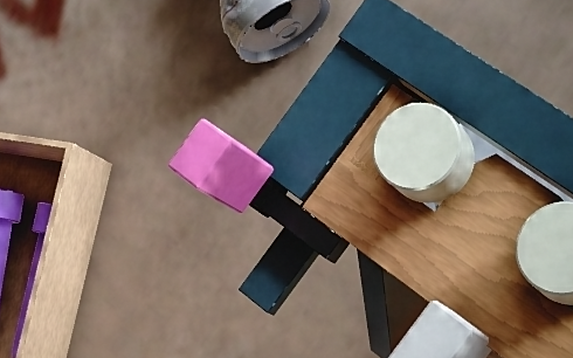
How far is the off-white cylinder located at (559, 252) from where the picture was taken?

0.387 m

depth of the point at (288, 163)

0.435 m

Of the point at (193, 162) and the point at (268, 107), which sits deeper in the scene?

The point at (268, 107)

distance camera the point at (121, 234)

0.824 m

